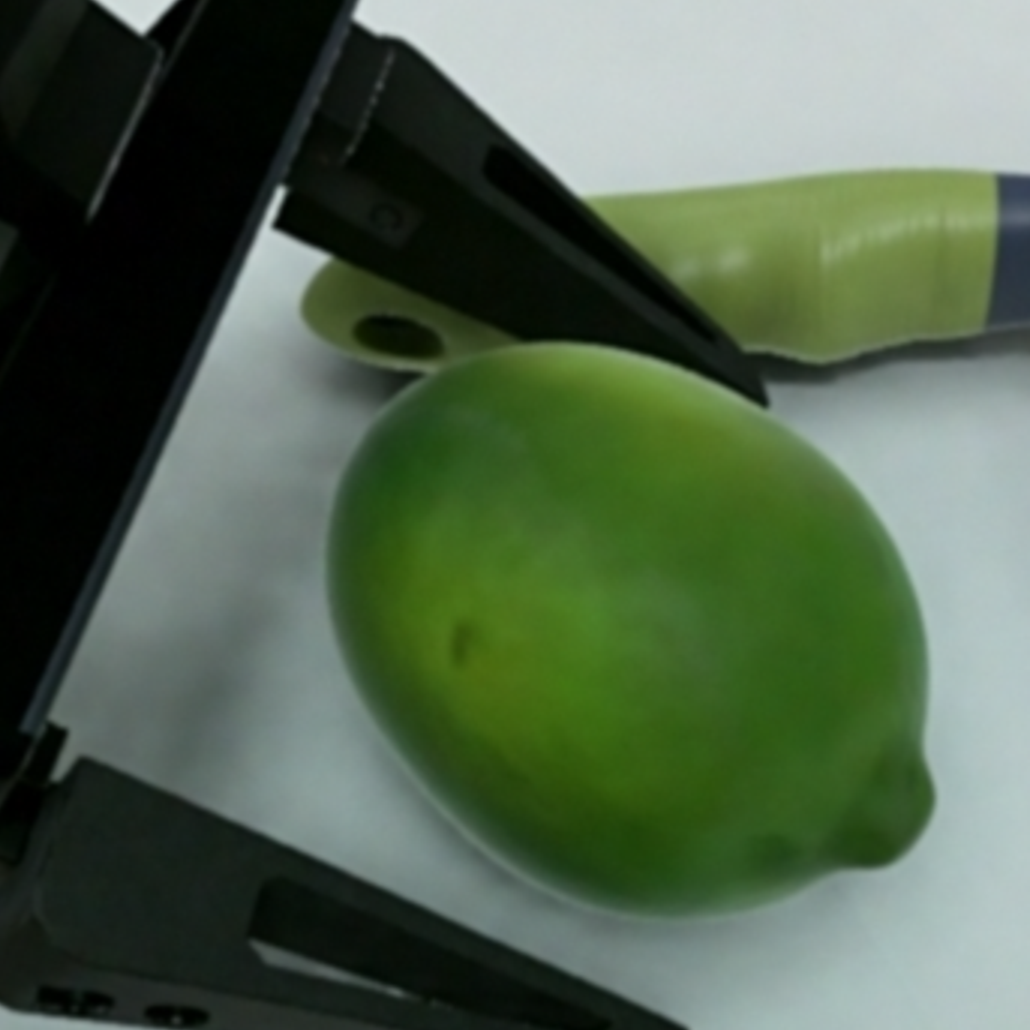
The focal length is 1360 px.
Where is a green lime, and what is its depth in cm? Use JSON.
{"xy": [626, 584], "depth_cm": 13.6}
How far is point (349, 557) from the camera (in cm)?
15.8
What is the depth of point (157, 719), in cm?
20.9
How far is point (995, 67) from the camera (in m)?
0.275
